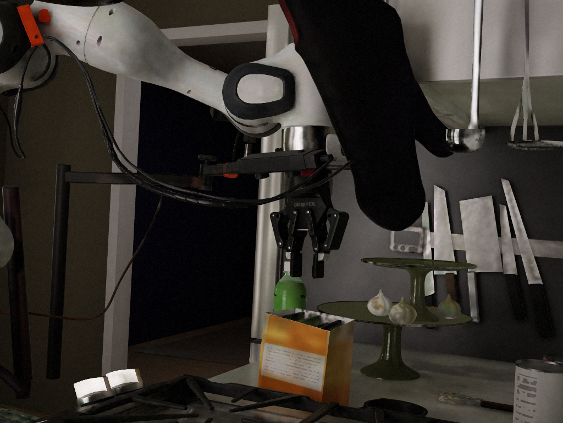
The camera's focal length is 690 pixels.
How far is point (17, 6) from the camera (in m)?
1.004
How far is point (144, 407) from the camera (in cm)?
98.5
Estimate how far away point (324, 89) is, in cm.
89.8
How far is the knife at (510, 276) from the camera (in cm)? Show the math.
Physical size ≈ 24.0 cm
Endpoints: (499, 210), (518, 319)
Size in the image = √((518 − 499)² + (319 − 210)²) = 111 px
Distance = focal length × physical size ÷ size in the image = 690 × 24.0 ÷ 111 = 149.2 cm
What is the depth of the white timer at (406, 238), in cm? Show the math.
Physical size ≈ 8.0 cm
Endpoints: (389, 237), (424, 240)
Size in the image = √((424 − 389)² + (240 − 237)²) = 35 px
Distance = focal length × physical size ÷ size in the image = 690 × 8.0 ÷ 35 = 157.7 cm
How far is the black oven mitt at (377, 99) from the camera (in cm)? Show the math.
Physical size ≈ 13.7 cm
Endpoints: (329, 119), (418, 83)
Size in the image = √((418 − 329)² + (119 − 83)²) = 96 px
Distance = focal length × physical size ÷ size in the image = 690 × 13.7 ÷ 96 = 98.5 cm
